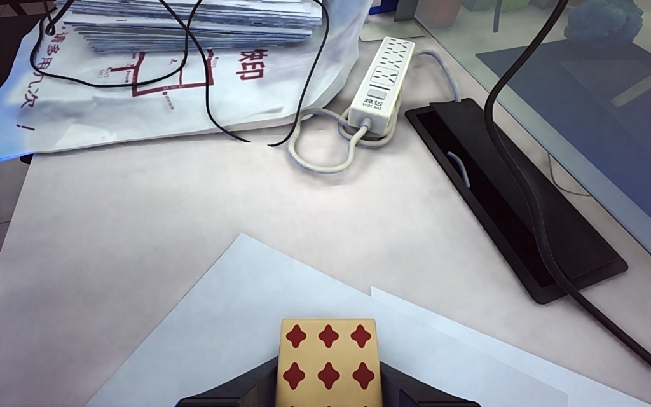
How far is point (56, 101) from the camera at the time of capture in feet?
0.929

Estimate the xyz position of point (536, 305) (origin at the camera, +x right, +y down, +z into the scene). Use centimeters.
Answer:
(19.0, 9.2, 21.6)

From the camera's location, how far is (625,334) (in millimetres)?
201

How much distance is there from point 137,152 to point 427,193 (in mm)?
340

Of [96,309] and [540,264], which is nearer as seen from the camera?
[96,309]

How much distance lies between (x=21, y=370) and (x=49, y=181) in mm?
183

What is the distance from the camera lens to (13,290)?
0.675 ft

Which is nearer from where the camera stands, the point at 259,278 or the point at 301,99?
the point at 259,278

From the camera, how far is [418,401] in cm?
10.0

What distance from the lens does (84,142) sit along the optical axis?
0.278 meters

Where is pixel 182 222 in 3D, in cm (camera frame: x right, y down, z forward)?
(-14.4, 1.9, 24.2)

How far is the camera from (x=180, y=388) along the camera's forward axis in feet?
0.579

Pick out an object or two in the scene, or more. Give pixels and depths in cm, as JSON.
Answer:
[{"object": "white paper sheet", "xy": [585, 392], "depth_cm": 18.5}, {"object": "black cable", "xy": [491, 126], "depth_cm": 22.7}]

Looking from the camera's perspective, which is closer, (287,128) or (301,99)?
(301,99)

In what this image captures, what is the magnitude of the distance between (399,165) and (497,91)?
113 millimetres

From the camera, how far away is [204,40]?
0.330 m

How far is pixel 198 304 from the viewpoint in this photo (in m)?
0.205

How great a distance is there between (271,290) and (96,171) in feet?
0.798
